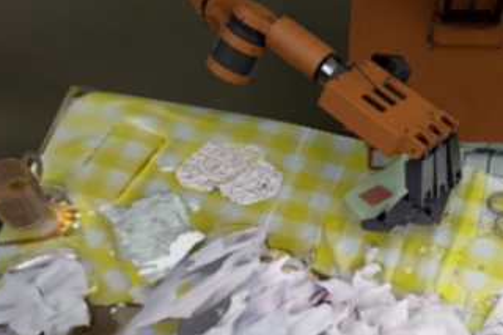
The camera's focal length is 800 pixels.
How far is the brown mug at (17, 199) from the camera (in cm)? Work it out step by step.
Actual span ≈ 11.0 cm
Endpoints: (5, 159), (27, 229)
Span in pixels = √((27 - 5)² + (229 - 159)²) = 73 px
Distance from the camera = focal length × actual span / span in pixels = 800 × 11.0 / 73 = 120.5 cm
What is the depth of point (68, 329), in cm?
111.2
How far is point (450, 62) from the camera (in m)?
1.912
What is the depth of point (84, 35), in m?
2.452
